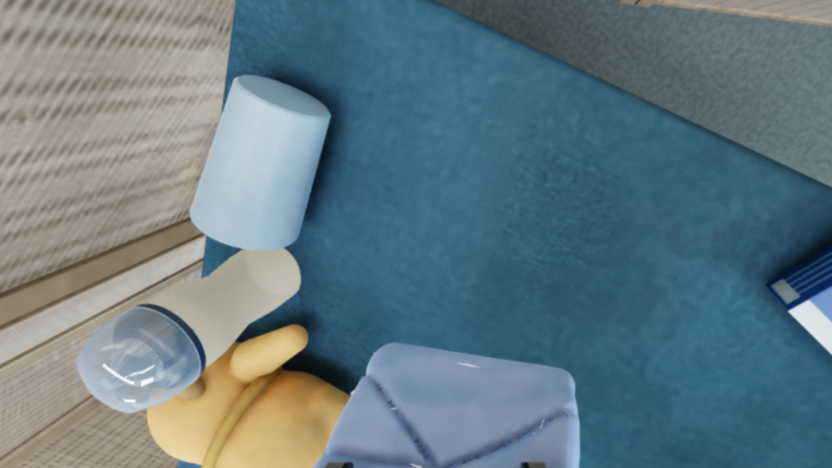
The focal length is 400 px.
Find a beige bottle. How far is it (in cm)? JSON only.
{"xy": [192, 331], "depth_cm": 24.1}
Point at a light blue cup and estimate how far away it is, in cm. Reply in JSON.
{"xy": [256, 150], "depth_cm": 23.6}
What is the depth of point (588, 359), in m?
0.304
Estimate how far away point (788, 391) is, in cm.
27.5
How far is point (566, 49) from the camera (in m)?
0.871
